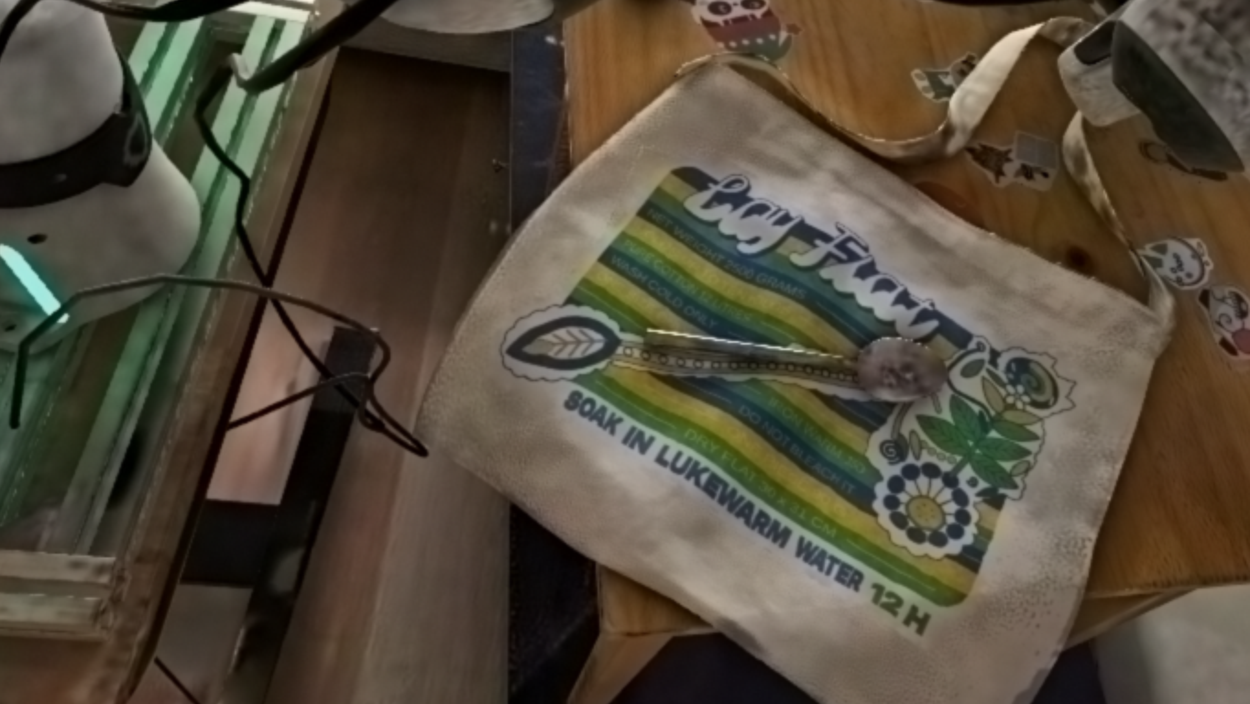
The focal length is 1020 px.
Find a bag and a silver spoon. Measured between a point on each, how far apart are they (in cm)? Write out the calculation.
Bag: at (961, 565), depth ≈ 50.2 cm
Silver spoon: at (884, 374), depth ≈ 55.2 cm
Gap in the image plane ≈ 9.3 cm
Depth gap = 55.2 − 50.2 = 5.0 cm
Straight-line distance = √(gap in the image plane² + depth gap²) = √(9.3² + 5.0²) = 10.6 cm
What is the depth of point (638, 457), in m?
0.494
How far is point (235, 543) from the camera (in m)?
1.243
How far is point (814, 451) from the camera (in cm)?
52.1
